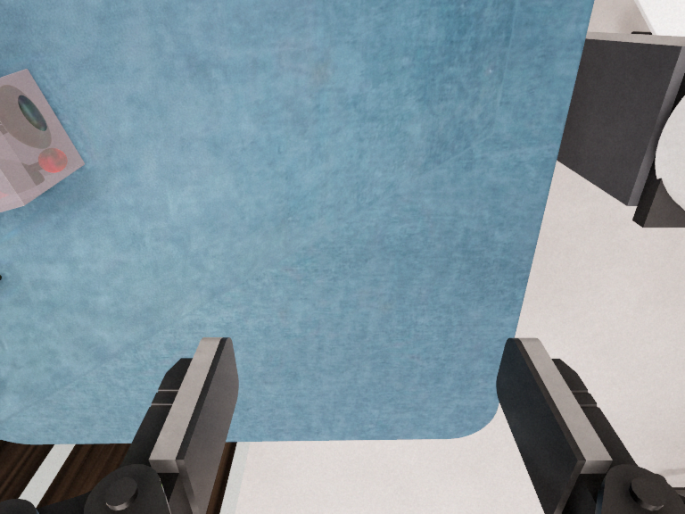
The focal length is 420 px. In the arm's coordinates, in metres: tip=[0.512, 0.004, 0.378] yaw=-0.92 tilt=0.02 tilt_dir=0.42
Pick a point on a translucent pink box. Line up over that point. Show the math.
Translucent pink box: pixel (44, 147)
Where the gripper would land: (349, 126)
Error right in the image ≈ -0.255 m
Error up in the image ≈ -0.011 m
Image right, in the arm's axes = (cos(yaw), sin(yaw)) = (cos(-0.92), sin(-0.92)) = (0.606, -0.796)
Image up, in the arm's axes = (-sin(yaw), cos(yaw)) = (0.796, 0.606)
Move = error right · image right + error up · image up = -0.255 · (0.606, -0.796) + (-0.011) · (0.796, 0.606) = (-0.163, 0.196) m
Goal = tip + move = (0.512, 0.004) + (-0.163, 0.196) = (0.349, 0.200) m
Distance to move = √((-0.163)² + 0.196²) = 0.255 m
Lined up already (within 0.02 m)? 0.255 ≥ 0.02, so no
